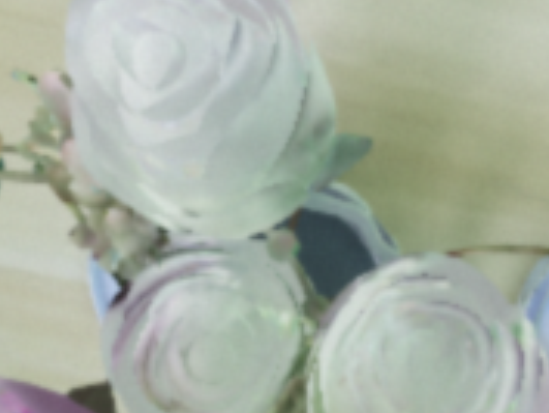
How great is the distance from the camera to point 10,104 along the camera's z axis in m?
0.257

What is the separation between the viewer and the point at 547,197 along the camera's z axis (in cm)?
25.3

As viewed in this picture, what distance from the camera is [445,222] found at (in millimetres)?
256

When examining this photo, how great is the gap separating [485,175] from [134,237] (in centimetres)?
22.2

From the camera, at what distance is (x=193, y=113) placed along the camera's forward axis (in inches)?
2.34

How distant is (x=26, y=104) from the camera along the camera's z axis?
257mm

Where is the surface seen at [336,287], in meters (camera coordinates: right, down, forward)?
(0.020, 0.027, 0.144)

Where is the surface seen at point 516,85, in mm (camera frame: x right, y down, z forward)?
(122, -56, 248)

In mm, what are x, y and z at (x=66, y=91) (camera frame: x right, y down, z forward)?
(-30, -15, 73)

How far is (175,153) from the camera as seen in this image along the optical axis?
0.059m

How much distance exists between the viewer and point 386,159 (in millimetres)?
254

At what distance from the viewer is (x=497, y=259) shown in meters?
0.258

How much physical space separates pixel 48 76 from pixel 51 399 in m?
0.051

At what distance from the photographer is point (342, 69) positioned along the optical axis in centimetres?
25.0

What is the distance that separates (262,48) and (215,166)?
0.017 m
